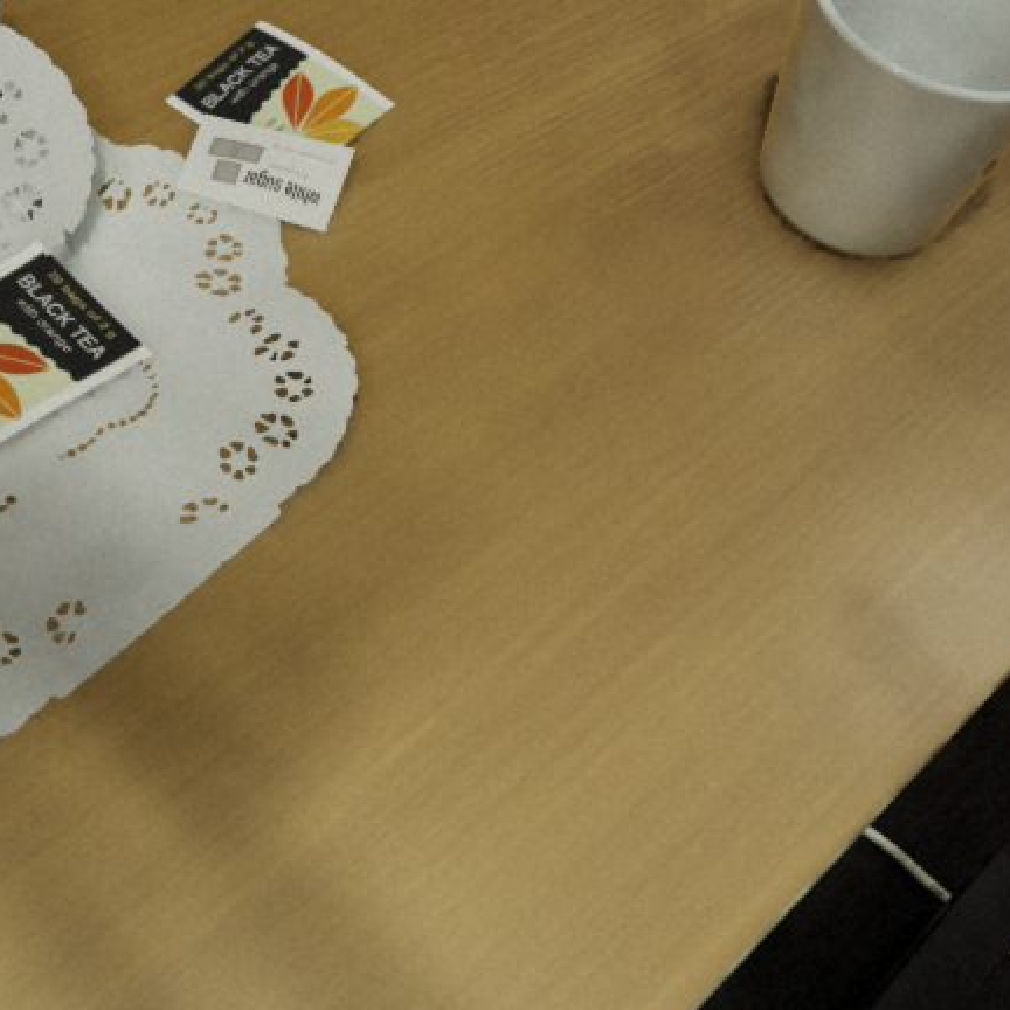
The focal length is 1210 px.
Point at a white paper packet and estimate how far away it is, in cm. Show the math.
Location: (272, 171)
Endpoints: (192, 148), (340, 191)
Size in pixels = √((340 − 192)² + (191 − 148)²) = 154 px
Real size ≈ 5.5 cm
Distance from the camera = focal length × real size / size in pixels = 1210 × 5.5 / 154 = 43.2 cm
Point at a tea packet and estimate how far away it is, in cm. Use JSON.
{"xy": [61, 333], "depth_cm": 38.5}
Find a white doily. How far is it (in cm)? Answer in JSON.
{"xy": [45, 550], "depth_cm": 35.6}
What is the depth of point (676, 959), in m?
0.330
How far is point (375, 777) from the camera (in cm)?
34.1
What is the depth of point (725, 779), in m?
0.355
